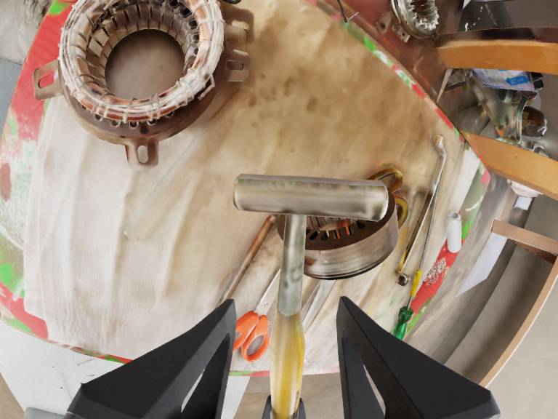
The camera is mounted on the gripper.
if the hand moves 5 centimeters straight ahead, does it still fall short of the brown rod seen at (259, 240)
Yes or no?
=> Yes
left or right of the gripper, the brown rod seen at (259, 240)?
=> Left
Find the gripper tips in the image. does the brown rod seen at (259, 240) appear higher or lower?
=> Higher
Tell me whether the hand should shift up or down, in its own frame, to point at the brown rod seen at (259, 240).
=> Down
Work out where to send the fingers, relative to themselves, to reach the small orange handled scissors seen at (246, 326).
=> 4.3 centimeters left, 13.4 centimeters down, 10.9 centimeters forward
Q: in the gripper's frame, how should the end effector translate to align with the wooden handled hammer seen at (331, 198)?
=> 1.7 centimeters right, 4.6 centimeters up
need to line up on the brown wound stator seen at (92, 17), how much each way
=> 9.5 centimeters left, 13.7 centimeters up
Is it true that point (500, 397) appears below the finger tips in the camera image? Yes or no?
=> Yes
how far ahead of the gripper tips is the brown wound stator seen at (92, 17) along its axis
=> Approximately 2.1 centimeters
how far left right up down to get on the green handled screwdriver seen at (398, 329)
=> 19.5 centimeters right, 26.0 centimeters down
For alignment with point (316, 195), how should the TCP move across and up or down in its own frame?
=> 1.1 centimeters right, 4.7 centimeters up
